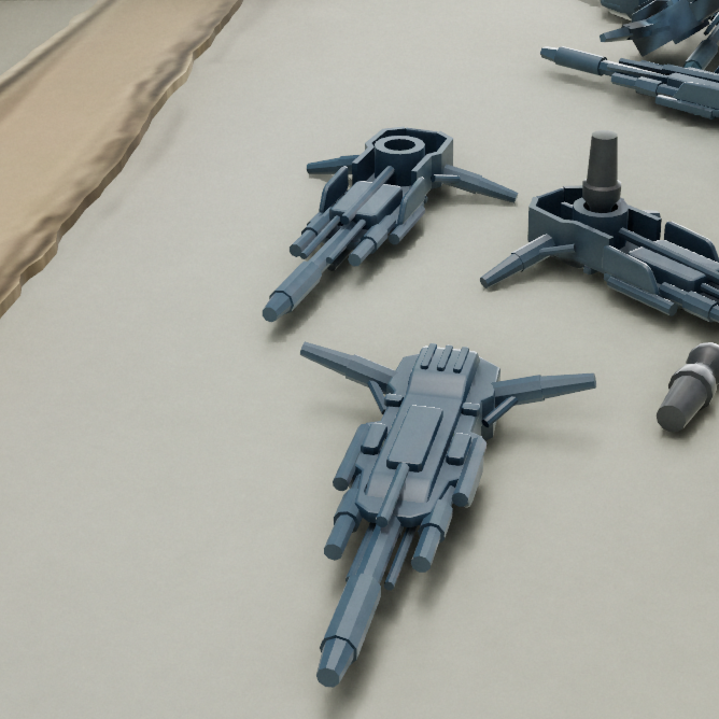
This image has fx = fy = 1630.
Q: Can you tell if point <350, 463> is closer to the camera than point <354, 252>? Yes or no?
A: yes
Q: What's the length of the vector from point <341, 536> to point <518, 270>? Give it in inches. Answer in a sentence.
A: The straight-line distance between point <341, 536> and point <518, 270> is 3.8 inches.
Q: In this picture, how far from the camera is point <393, 576>? Give it in inches. Answer in a sentence.
A: The camera's distance to point <393, 576> comes out to 8.5 inches.
Q: Checking: how far is point <518, 270> from my camera right now? Give it in inches. Answer in a sentence.
A: The scene depth at point <518, 270> is 12.0 inches.
Q: Would you say point <659, 44> or point <341, 536> is farther from the camera? Answer in a sentence.
A: Comparing point <341, 536> and point <659, 44>, the more distant object is point <659, 44>.
Q: Estimate the distance from the camera to point <663, 1>. Give it in inches. Answer in a sentence.
A: Measured from the camera, point <663, 1> is 15.8 inches away.
Q: Measure point <350, 463> to point <354, 252>, straight line. Give it in inches. Answer in a sentence.
A: The real-world distance between point <350, 463> and point <354, 252> is approximately 3.0 inches.
